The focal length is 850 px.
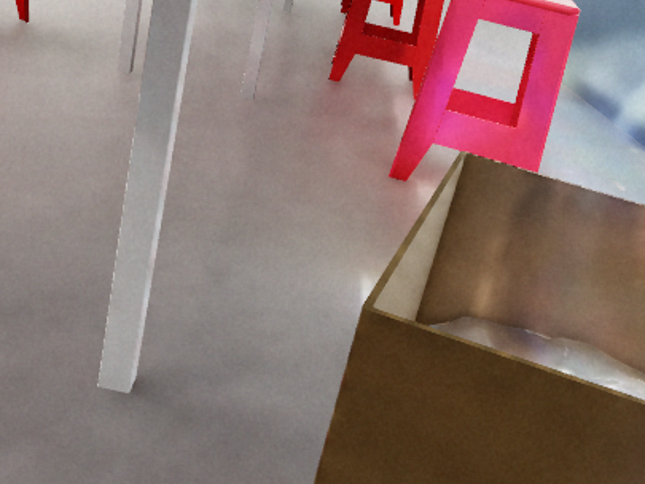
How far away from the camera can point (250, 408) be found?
108.1 centimetres

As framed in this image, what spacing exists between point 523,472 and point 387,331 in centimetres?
10.4

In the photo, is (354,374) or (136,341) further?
(136,341)

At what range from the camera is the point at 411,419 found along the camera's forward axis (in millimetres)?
462

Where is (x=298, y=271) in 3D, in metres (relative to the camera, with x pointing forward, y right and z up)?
(1.498, -0.042, -0.052)

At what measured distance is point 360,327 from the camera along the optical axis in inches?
17.87

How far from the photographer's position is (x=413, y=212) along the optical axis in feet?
6.333

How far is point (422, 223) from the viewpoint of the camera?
1.951ft

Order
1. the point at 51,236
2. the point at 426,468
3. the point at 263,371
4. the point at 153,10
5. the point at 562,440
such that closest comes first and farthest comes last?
the point at 562,440
the point at 426,468
the point at 153,10
the point at 263,371
the point at 51,236

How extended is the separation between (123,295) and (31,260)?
380 millimetres

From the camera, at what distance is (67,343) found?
3.681 ft

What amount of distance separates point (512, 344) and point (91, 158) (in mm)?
1213

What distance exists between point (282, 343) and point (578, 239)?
0.564 metres

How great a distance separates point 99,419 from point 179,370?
15.7cm

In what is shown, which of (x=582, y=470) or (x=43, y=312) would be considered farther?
(x=43, y=312)

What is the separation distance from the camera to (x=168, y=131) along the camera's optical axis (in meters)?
0.923

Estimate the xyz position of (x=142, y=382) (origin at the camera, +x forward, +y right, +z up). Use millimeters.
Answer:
(1078, -229, -179)

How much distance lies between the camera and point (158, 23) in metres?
0.880

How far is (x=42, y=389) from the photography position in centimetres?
101.7

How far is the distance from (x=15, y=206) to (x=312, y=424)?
2.364ft

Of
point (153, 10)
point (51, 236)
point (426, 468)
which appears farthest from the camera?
point (51, 236)

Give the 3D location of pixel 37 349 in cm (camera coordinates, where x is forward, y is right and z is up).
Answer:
(109.2, -36.8, -13.9)

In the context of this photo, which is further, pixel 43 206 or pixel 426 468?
pixel 43 206
